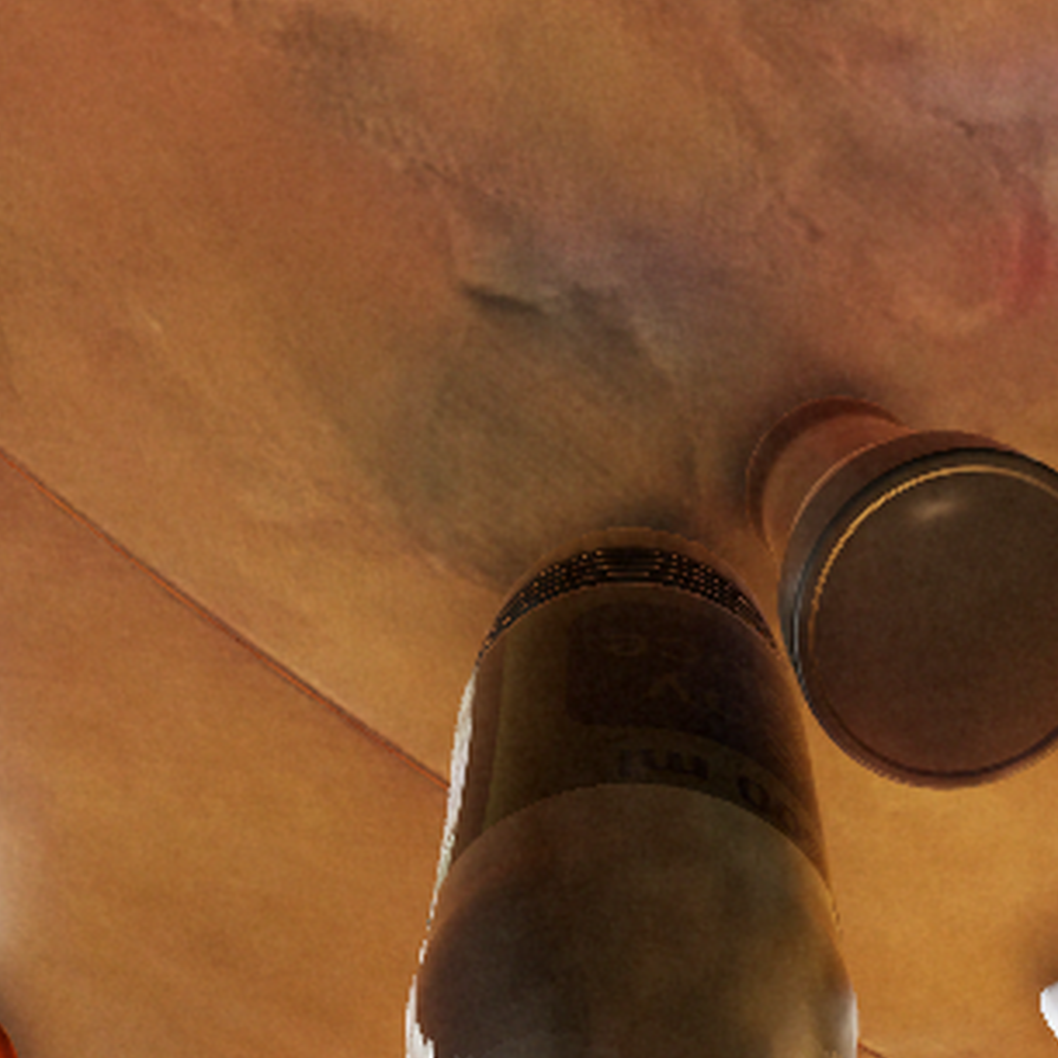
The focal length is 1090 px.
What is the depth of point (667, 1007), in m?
0.100
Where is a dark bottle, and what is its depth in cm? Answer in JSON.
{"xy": [549, 1000], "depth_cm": 10.1}
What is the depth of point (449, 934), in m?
0.117
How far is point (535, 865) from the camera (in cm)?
11.8
